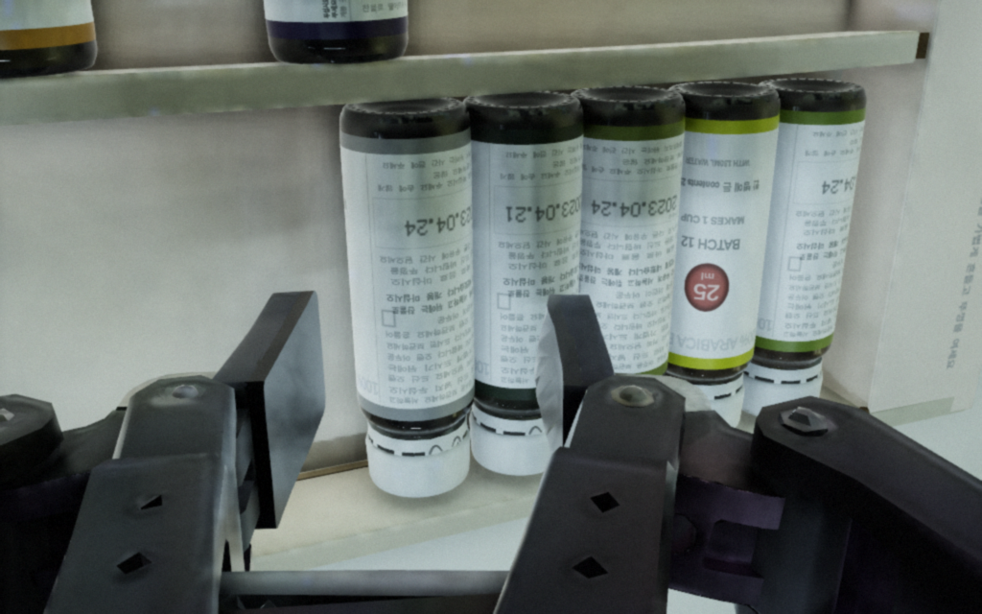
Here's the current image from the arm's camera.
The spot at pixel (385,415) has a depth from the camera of 17.8 centimetres.
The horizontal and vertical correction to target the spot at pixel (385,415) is 1.0 centimetres left and 2.3 centimetres down.
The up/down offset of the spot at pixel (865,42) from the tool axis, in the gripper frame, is 4.4 centimetres up.
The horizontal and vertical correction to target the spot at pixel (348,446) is 2.1 centimetres left and 4.1 centimetres down.
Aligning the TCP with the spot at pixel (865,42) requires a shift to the right.
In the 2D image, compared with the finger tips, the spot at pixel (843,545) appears lower.
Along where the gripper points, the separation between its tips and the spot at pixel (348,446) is 3.8 centimetres.
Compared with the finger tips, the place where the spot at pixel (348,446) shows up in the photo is lower.
